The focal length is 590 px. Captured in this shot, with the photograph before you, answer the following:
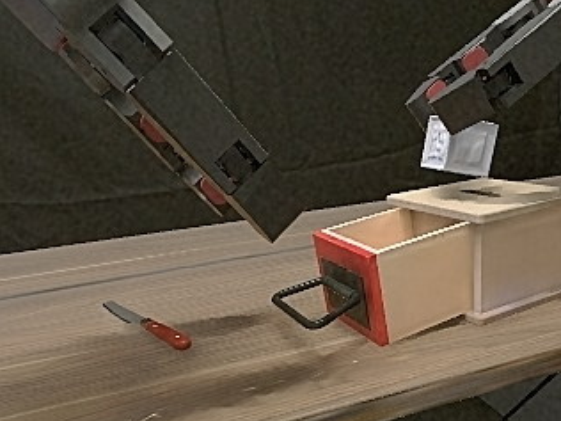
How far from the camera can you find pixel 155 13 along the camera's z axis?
1077 mm

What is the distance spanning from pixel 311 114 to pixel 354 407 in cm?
80.1

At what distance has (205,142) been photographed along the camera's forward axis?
16.34 inches

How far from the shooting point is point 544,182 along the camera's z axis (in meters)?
1.268

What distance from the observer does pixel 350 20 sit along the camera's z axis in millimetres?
1173

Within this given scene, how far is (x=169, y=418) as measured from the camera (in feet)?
1.465

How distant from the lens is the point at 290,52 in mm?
1139

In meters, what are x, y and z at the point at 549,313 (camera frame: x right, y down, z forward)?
(0.272, 0.103, 0.555)

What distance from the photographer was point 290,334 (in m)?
0.579

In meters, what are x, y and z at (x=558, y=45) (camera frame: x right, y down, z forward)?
(0.247, -0.143, 0.517)

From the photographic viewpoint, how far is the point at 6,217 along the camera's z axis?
3.439 ft
